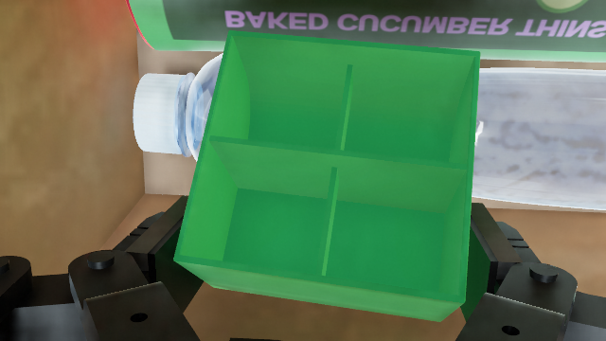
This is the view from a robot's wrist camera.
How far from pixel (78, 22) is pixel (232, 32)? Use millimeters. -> About 86mm.
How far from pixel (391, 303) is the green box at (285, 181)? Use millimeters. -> About 44mm.
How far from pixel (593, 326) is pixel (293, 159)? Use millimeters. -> About 73mm.
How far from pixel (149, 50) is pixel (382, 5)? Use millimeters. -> About 125mm.
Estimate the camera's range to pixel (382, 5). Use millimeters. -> About 189mm.
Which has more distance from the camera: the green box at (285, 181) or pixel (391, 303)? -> The green box at (285, 181).
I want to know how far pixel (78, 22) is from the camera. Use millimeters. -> About 202mm.
